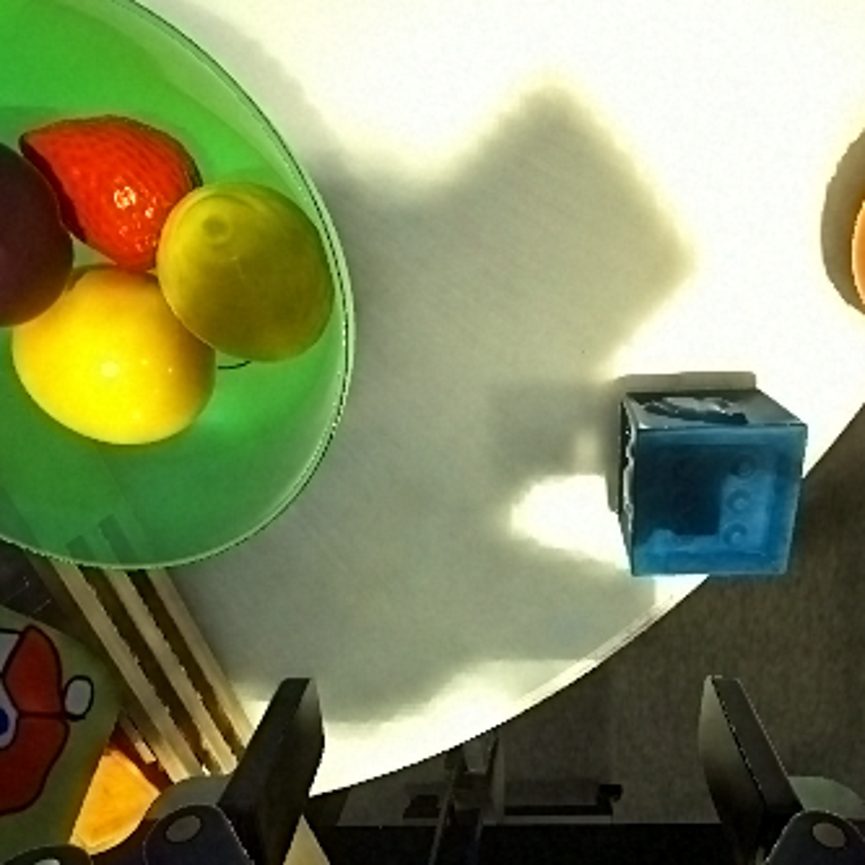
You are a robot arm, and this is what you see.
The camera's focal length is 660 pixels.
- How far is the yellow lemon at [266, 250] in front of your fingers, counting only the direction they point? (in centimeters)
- 7 cm
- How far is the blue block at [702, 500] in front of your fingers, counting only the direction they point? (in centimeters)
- 8 cm
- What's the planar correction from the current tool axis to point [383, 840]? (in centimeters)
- 9 cm left, 30 cm down
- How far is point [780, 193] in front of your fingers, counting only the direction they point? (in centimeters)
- 13 cm
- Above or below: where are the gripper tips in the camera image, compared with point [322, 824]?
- above
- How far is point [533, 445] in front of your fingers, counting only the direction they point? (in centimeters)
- 13 cm
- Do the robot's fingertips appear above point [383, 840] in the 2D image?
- yes
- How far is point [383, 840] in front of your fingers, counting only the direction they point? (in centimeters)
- 20 cm
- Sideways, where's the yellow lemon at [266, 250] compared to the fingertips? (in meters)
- 0.07 m left
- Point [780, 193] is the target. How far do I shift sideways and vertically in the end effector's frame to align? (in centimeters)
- 9 cm right, 11 cm up
